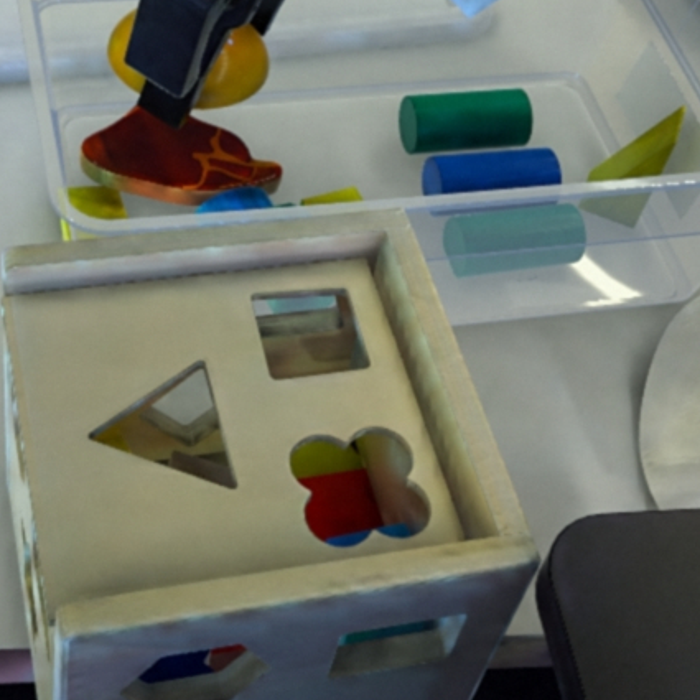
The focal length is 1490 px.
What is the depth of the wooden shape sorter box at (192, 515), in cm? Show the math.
Real size ~ 16.2 cm
Edge pixels: (15, 540), (507, 472)
Size in pixels = sqrt((507 - 15)**2 + (540 - 472)**2) = 497 px
Distance = focal length * real size / size in pixels = 1490 * 16.2 / 497 = 48.6 cm
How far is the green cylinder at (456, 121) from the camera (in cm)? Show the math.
Real size ~ 6.5 cm
Edge pixels: (398, 125), (531, 116)
Size in pixels = sqrt((531 - 398)**2 + (125 - 116)**2) = 133 px
Distance = focal length * real size / size in pixels = 1490 * 6.5 / 133 = 72.8 cm
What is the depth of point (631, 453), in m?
0.637
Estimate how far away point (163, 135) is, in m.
0.711
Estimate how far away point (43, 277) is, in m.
0.493
